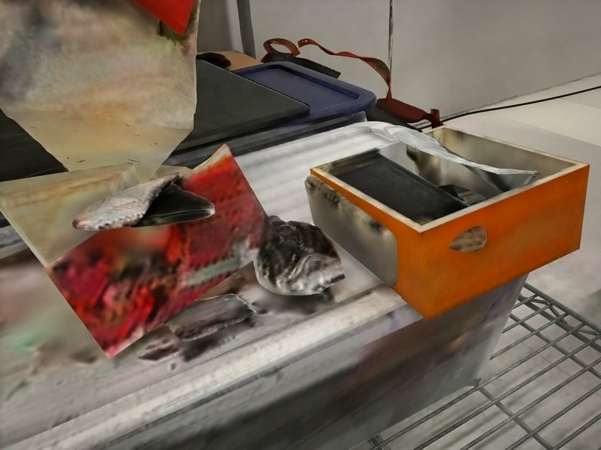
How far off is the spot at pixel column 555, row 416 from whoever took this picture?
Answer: 0.450 m.
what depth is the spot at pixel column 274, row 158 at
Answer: 0.536 m.
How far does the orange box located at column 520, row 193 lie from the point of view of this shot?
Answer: 0.305 m.
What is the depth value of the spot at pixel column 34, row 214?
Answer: 0.265 m.
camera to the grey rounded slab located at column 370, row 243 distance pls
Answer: 0.327 m.
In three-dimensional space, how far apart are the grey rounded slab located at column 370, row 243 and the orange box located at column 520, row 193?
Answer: 0.093 m.
